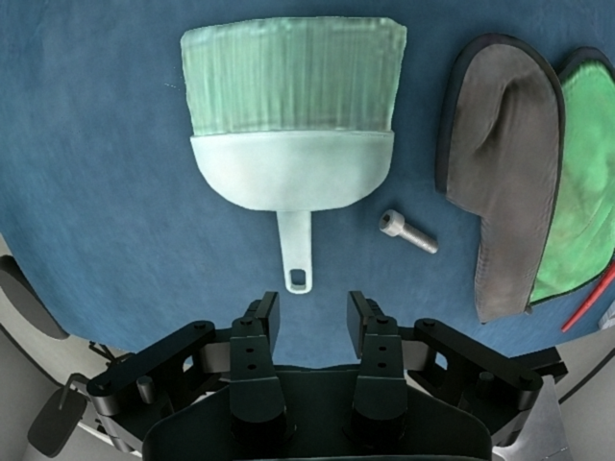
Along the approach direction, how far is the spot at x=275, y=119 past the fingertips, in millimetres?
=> 11 millimetres
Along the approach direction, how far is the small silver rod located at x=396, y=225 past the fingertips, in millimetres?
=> 31 millimetres
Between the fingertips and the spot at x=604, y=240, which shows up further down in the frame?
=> the fingertips
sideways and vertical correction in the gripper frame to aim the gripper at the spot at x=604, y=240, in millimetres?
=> right by 299 millimetres and up by 30 millimetres
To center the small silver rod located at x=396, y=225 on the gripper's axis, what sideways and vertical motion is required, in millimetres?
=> right by 53 millimetres and up by 43 millimetres
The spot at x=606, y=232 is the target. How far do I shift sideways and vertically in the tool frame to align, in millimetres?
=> right by 293 millimetres and up by 39 millimetres
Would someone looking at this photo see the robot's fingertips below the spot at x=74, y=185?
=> yes
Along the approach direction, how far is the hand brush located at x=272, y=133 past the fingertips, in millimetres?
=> 13 millimetres
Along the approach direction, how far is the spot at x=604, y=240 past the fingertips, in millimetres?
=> 29 millimetres
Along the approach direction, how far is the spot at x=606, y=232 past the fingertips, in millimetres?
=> 25 millimetres
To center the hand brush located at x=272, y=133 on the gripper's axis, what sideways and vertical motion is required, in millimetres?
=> left by 23 millimetres and up by 96 millimetres
